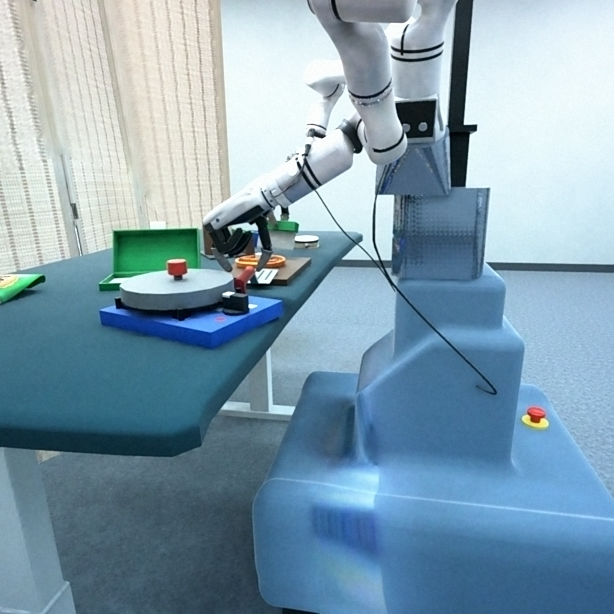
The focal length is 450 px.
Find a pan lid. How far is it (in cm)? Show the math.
Location: (150, 293)
Opposite edges: (120, 288), (233, 279)
Size in pixels = sqrt((233 - 120)**2 + (288 - 279)**2) = 113 px
True size ~ 15.4 cm
Distance = focal length * true size / size in pixels = 450 * 15.4 / 113 = 61.3 cm
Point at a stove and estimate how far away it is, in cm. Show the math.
Location: (235, 307)
Opposite edges: (112, 326), (282, 314)
Size in pixels = sqrt((282 - 112)**2 + (326 - 314)**2) = 170 px
True size ~ 23.9 cm
Distance = focal length * true size / size in pixels = 450 * 23.9 / 170 = 63.3 cm
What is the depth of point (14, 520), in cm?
58.8
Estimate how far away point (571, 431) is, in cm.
170.3
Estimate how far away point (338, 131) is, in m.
0.647
